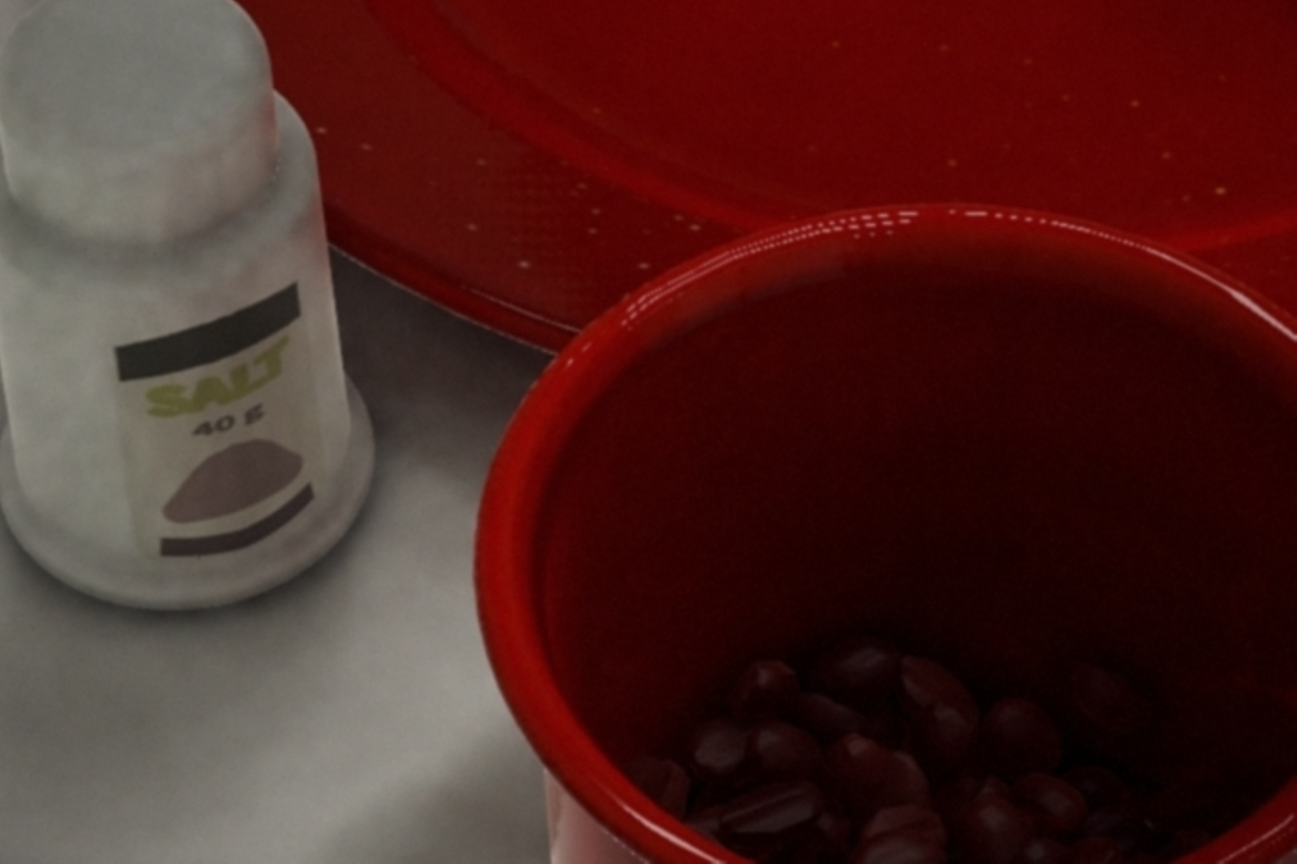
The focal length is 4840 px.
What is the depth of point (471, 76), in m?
0.609
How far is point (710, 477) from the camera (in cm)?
50.3
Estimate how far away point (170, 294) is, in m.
0.528
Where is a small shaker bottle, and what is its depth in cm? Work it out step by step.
Location: (189, 366)
Endpoints: (4, 381), (338, 335)
Span in pixels = sqrt((338 - 4)**2 + (381 - 335)**2) = 337 px
Actual span ~ 3.8 cm
Depth = focal length * actual span / span in pixels = 4840 * 3.8 / 337 = 54.6 cm
